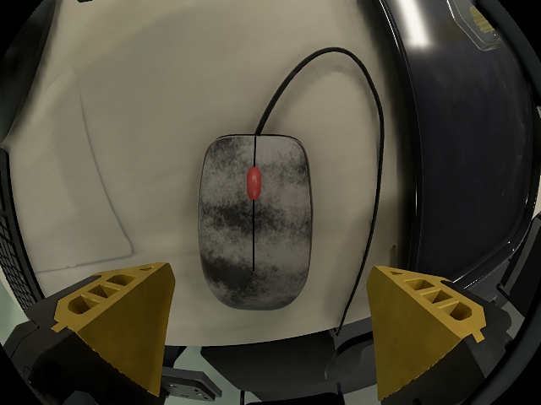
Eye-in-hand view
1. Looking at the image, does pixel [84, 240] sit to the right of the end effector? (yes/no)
no
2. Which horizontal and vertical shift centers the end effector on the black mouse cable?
right 2 millimetres, then up 76 millimetres
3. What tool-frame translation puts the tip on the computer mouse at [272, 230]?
right 1 millimetre, then up 21 millimetres, then forward 6 millimetres
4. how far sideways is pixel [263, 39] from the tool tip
left 5 millimetres
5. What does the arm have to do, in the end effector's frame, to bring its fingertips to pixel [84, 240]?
left 158 millimetres, then down 15 millimetres, then forward 29 millimetres
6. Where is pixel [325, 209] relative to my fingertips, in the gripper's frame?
right 31 millimetres, then up 13 millimetres, then forward 40 millimetres
